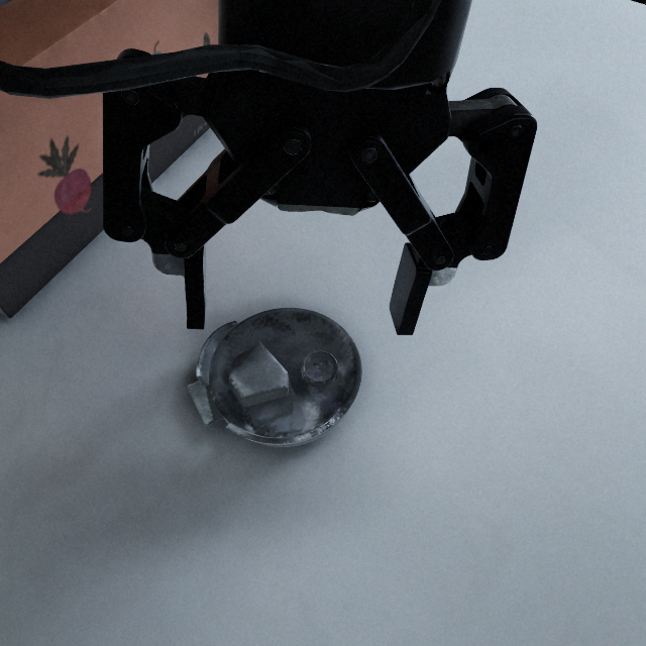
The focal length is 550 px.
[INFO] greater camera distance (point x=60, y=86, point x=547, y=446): Point x=547, y=446
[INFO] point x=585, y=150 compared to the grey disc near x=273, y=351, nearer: The grey disc near x=273, y=351
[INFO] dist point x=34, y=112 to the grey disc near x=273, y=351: 0.172 meters
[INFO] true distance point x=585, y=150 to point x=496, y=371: 0.218 meters
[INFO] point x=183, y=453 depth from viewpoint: 0.288 meters
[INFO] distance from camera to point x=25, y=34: 0.269 meters
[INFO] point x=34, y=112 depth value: 0.277 meters
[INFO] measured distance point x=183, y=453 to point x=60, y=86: 0.225 meters
